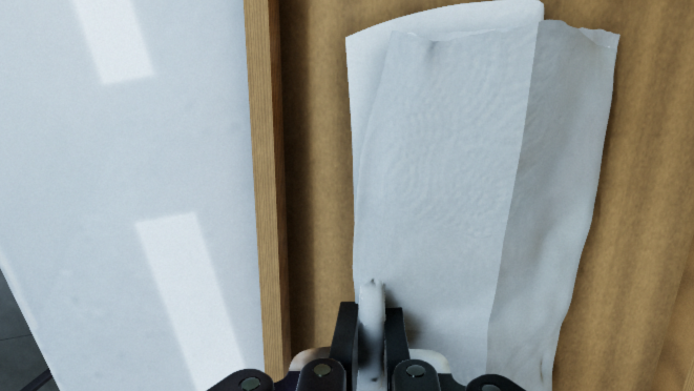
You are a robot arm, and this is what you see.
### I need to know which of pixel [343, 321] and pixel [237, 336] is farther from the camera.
pixel [237, 336]

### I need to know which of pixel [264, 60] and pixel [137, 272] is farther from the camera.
pixel [137, 272]

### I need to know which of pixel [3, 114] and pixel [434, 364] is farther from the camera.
pixel [3, 114]

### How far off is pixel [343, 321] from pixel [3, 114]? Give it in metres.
0.164

